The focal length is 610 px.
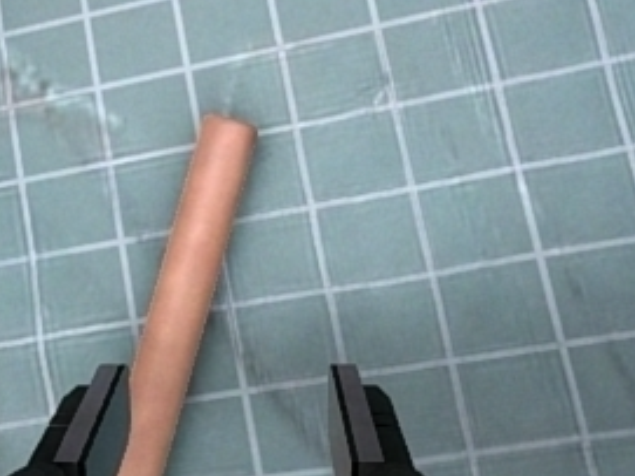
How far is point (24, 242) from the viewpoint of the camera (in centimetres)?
29.9

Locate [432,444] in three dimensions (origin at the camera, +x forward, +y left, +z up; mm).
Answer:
(296, -48, -86)

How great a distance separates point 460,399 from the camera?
29.5cm

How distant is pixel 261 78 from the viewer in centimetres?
28.5

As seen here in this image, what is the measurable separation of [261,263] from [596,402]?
0.155 meters

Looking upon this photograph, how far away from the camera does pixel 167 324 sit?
0.273 m

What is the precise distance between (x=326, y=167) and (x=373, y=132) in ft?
0.090

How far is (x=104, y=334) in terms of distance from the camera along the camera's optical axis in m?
0.300

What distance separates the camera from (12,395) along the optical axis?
1.001 ft

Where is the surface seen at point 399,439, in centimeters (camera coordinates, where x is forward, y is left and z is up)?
(14.7, -1.7, -4.2)

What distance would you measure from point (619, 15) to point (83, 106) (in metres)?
0.257

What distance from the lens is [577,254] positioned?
0.937ft

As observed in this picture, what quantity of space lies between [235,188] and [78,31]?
119 mm

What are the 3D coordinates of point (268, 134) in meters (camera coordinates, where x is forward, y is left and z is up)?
(0.287, 0.025, 0.051)

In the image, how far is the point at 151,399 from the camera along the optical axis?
0.276 m

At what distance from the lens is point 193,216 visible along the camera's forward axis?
0.268 metres
